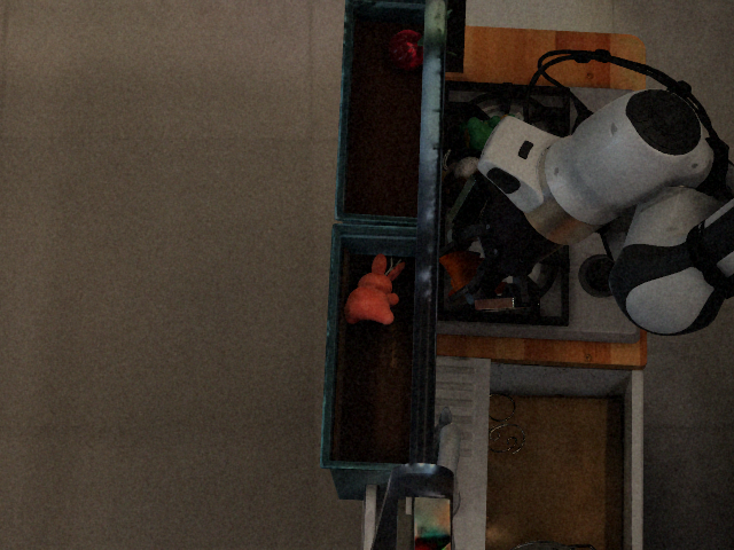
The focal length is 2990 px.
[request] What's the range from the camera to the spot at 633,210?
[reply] about 2.71 m
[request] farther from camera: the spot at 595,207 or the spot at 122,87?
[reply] the spot at 122,87
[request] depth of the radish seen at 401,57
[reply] about 3.06 m
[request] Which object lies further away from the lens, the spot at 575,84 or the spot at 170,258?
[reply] the spot at 170,258
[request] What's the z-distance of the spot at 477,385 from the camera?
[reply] about 3.09 m
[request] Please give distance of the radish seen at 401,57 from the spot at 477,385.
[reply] about 0.35 m
